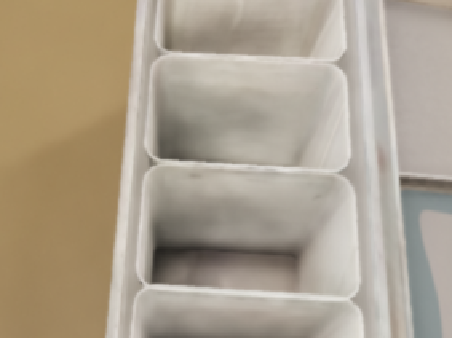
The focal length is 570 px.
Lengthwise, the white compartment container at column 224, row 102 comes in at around 9.3 cm.
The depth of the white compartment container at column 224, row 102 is 29.3 cm.
